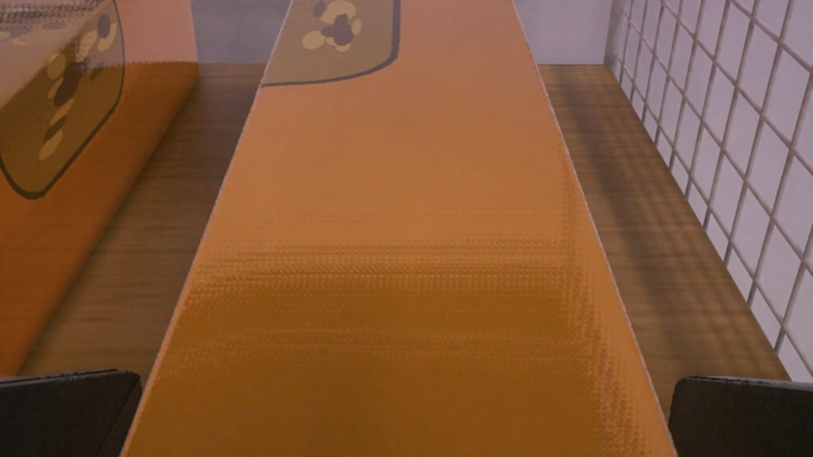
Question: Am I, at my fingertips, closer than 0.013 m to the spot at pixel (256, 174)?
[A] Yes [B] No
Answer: B

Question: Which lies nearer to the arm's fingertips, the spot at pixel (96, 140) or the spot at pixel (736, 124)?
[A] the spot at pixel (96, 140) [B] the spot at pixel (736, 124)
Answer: A

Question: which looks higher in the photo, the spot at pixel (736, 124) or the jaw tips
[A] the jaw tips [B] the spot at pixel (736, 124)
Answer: B

